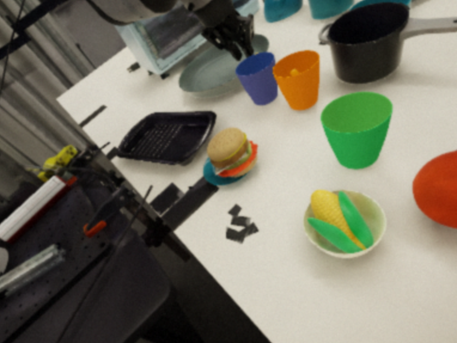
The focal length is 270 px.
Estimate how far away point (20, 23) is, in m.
0.763
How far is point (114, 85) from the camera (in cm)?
105.7
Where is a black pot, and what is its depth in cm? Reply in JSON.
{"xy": [366, 34], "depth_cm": 49.1}
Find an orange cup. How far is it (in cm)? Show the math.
Location: (303, 97)
Endpoints: (296, 52), (296, 109)
Span in the image = 109 - 52 = 57 px
Actual span ≈ 10.0 cm
Distance = focal length × actual span / span in the image = 270 × 10.0 / 57 = 47.4 cm
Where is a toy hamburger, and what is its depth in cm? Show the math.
Location: (229, 142)
Endpoints: (207, 152), (257, 152)
Span in the image = 257 - 207 = 50 px
Actual span ≈ 7.9 cm
Distance = focal length × actual span / span in the image = 270 × 7.9 / 50 = 42.7 cm
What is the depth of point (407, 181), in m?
0.328
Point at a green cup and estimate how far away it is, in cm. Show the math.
Location: (343, 130)
Endpoints: (356, 92), (356, 169)
Span in the image = 169 - 92 = 77 px
Actual span ≈ 10.0 cm
Distance = focal length × actual span / span in the image = 270 × 10.0 / 77 = 35.1 cm
